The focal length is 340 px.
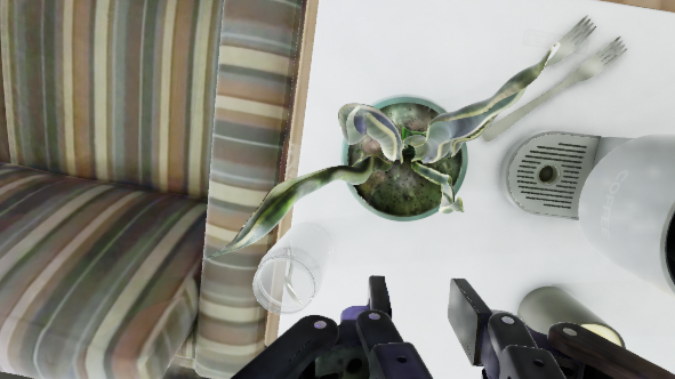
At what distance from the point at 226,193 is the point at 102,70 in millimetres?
433

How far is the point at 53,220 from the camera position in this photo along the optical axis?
645 millimetres

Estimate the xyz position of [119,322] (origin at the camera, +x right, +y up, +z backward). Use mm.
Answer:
(-312, -194, -511)

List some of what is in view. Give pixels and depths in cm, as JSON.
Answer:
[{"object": "silver fork", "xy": [584, 72], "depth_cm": 39.8}, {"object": "green plant", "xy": [391, 136], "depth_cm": 21.2}]

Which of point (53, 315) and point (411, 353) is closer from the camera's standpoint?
point (411, 353)

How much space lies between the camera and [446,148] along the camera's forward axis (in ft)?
0.84

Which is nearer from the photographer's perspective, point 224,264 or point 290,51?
point 290,51

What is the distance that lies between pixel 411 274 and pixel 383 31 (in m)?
0.33

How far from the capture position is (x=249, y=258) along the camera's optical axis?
56.4 cm

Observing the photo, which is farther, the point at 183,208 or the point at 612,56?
the point at 183,208

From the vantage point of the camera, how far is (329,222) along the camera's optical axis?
0.49 metres

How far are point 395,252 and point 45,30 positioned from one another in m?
0.82

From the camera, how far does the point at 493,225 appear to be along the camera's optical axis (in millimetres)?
460

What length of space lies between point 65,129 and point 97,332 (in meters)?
0.49

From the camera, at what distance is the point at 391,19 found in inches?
17.09

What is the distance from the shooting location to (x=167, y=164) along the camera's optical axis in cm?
76.1

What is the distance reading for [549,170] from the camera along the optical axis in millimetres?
422

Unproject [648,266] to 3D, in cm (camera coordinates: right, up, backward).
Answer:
(18.8, -4.7, -19.1)
